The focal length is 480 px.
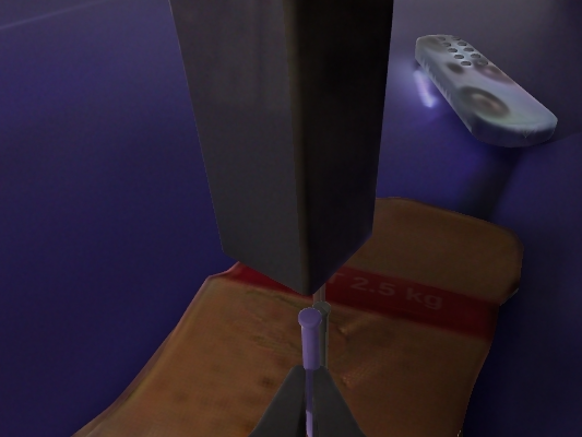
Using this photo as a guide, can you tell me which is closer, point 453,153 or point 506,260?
point 506,260

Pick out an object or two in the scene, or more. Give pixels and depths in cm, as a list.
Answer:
- white remote control (448, 59): 38.7 cm

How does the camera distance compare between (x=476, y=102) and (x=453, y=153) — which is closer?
(x=453, y=153)

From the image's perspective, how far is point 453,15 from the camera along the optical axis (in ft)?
1.802

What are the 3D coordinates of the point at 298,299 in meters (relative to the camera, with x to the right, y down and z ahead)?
(0.003, 0.030, 0.178)

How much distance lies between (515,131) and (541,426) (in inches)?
7.59

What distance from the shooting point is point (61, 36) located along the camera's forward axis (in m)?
0.521

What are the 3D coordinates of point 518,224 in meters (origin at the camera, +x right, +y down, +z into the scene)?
(0.116, 0.003, 0.241)

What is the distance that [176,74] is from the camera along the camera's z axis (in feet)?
1.383

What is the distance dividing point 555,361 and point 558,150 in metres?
0.172

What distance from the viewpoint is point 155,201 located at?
0.878 ft

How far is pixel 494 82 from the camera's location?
34.6 centimetres

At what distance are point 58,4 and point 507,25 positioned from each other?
0.554 metres

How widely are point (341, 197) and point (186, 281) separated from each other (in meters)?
0.160

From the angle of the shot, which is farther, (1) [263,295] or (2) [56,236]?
(2) [56,236]

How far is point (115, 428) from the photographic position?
0.146 metres

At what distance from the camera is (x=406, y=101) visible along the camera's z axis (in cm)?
36.4

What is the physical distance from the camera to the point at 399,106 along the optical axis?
35.7 cm
